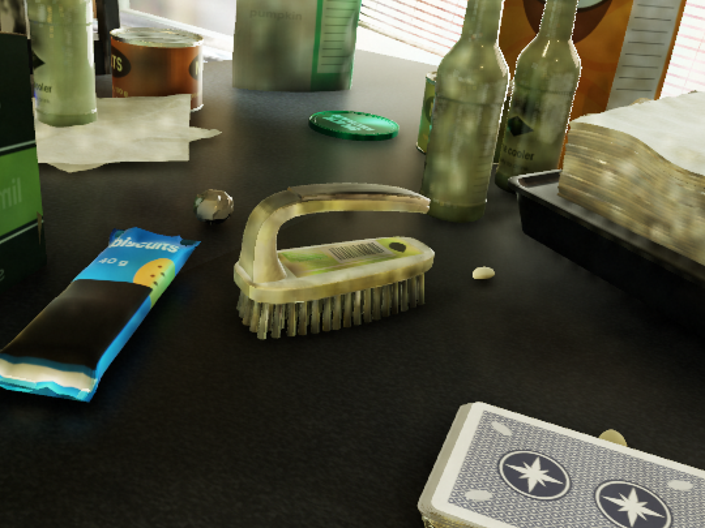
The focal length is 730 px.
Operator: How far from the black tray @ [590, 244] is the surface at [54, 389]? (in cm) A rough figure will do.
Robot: 30
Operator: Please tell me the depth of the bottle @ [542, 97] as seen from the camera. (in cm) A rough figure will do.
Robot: 52
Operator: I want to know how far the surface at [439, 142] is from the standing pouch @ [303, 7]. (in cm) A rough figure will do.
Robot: 37
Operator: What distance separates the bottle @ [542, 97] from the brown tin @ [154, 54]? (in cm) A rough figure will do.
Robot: 34
